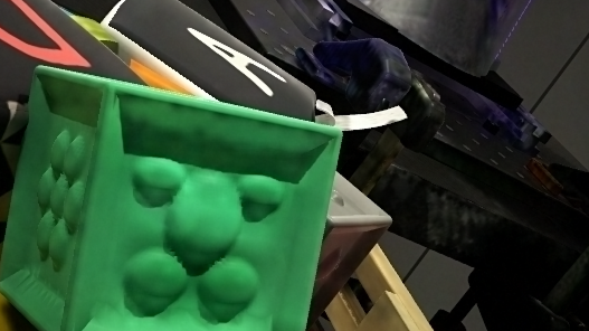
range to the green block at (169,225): 23.1 cm.
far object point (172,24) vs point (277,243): Point (172,24).
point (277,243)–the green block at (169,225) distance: 2.6 cm.
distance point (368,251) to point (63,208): 11.9 cm.
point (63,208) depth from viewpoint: 24.0 cm.
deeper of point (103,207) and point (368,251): Point (368,251).
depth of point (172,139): 23.0 cm.
